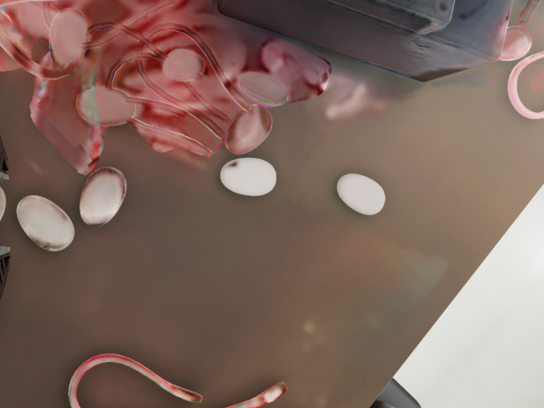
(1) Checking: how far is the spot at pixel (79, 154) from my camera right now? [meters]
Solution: Close to 0.219 meters.
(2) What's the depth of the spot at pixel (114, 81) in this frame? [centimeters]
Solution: Maybe 22.5 centimeters.
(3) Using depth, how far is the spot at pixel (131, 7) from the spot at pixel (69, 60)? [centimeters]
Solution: It's about 2.4 centimeters.
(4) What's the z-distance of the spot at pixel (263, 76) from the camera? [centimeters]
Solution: Close to 23.8 centimeters.
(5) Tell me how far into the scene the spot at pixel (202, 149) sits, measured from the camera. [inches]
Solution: Around 8.9 inches.
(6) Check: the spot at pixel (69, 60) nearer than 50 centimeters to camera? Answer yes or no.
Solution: yes
